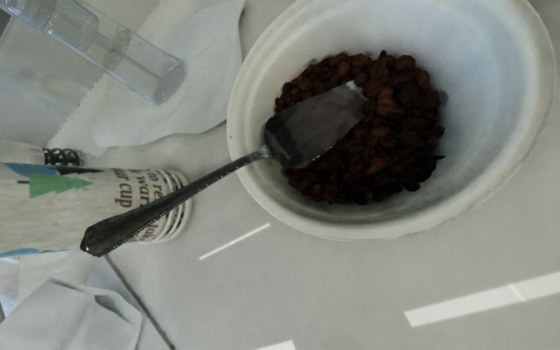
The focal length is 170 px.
Compute the norm of the vector from the point at (105, 145) to the metal serving utensil at pixel (301, 135). Reply in plain English. Roughly 0.352 m.
Is the point at (105, 145) farther from the camera than the metal serving utensil at pixel (301, 135), or is it the other way around? Reply in plain English. The point at (105, 145).
Between the point at (428, 305) and the point at (213, 224), how much farther out is the latter? Reply in plain English. It's 0.078 m deeper.
What's the z-distance of the point at (407, 213) from the camera? Reply in plain English. That's 0.078 m.
What distance separates the point at (459, 227) from the camera? Reply in plain English. Somewhere near 0.109 m.
Tell me how far into the scene the point at (381, 197) sits, measured from the camera. Reply in plain English. 0.094 m.
How far is the point at (213, 224) located from the point at (428, 305)? Reply in plain English. roughly 0.191 m
Could you estimate how far the point at (527, 148) is from the camera? Reply in plain English. Somewhere near 0.063 m.
